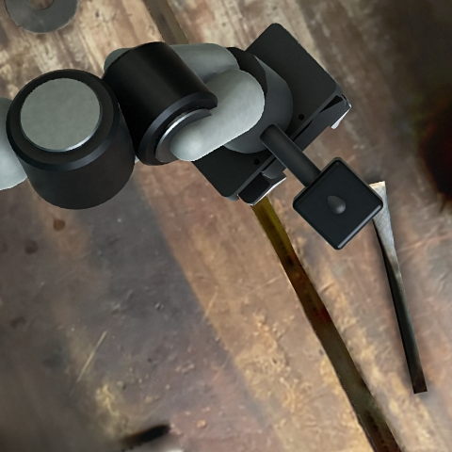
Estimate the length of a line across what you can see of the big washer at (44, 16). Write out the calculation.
Real size ≈ 4.6 cm
Opposite edges: (10, 16), (73, 16)
Apparent size = 73 - 10 = 63 px
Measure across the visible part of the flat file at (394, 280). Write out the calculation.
Real size ≈ 15.0 cm
Opposite edges: (375, 183), (417, 393)
Apparent size = √((417 - 375)² + (393 - 183)²) = 214 px
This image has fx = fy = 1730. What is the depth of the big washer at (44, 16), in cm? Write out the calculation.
Depth = focal length × real size / apparent size = 1730 × 4.6 / 63 = 126.3 cm
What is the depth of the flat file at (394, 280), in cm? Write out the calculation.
Depth = focal length × real size / apparent size = 1730 × 15.0 / 214 = 121.3 cm
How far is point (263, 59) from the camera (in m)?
1.105
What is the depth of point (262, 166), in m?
1.094
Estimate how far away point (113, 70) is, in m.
0.996
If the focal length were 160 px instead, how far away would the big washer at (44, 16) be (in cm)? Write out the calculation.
Depth = focal length × real size / apparent size = 160 × 4.6 / 63 = 11.7 cm
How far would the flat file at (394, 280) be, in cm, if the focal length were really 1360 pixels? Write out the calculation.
Depth = focal length × real size / apparent size = 1360 × 15.0 / 214 = 95.3 cm
